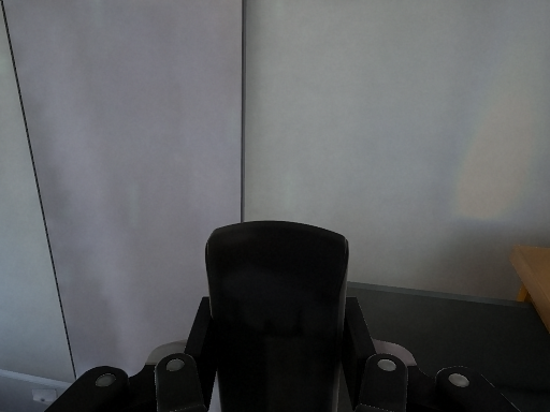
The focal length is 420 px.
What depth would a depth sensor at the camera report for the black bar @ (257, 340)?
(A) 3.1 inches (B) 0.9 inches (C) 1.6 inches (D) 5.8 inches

D

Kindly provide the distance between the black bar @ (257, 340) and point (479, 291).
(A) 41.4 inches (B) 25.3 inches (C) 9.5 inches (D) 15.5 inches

B

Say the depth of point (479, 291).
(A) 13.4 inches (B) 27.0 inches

B

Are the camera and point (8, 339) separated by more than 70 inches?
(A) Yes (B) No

B

